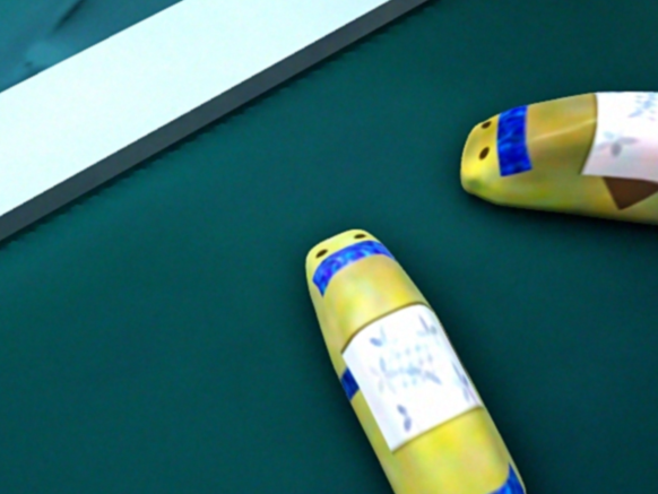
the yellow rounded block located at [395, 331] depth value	0.12m.
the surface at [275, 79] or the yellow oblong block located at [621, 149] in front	The yellow oblong block located at [621, 149].
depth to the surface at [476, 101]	0.19m.
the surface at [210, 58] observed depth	0.20m.
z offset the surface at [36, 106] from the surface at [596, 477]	0.06m.
